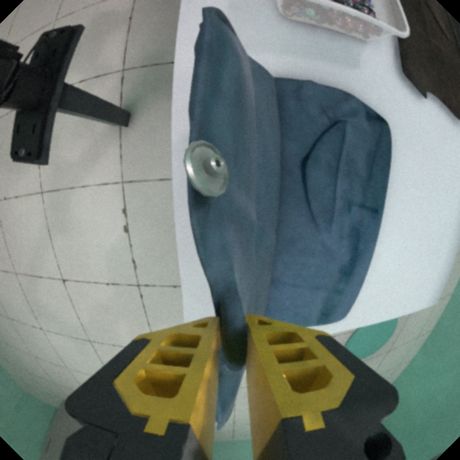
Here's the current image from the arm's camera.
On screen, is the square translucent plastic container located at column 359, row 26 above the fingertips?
Yes.
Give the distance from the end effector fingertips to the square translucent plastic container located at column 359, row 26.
342 millimeters.
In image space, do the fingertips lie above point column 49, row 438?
Yes.
